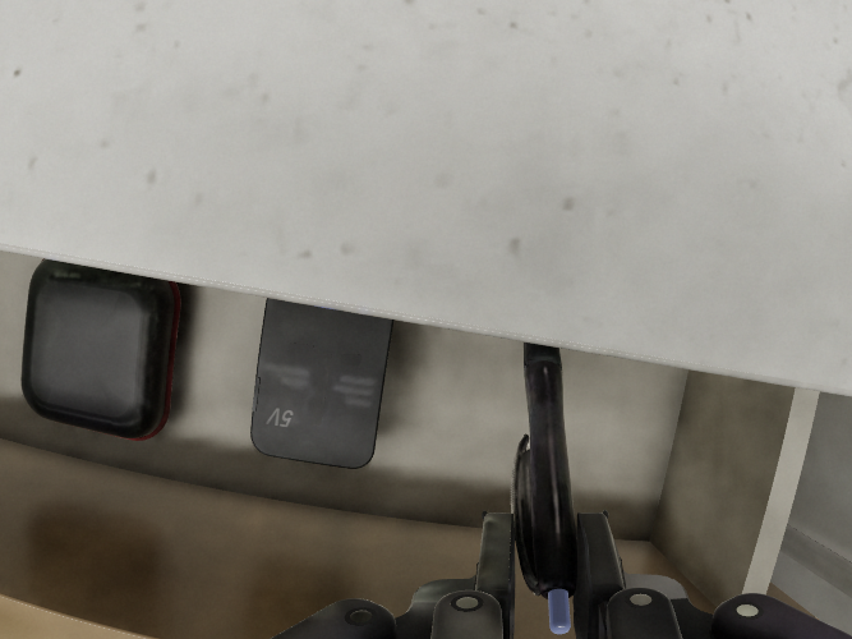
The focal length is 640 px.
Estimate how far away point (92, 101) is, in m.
0.096
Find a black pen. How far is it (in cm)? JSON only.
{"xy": [537, 481], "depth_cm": 15.9}
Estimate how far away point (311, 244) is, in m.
0.108
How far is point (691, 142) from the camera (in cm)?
12.1
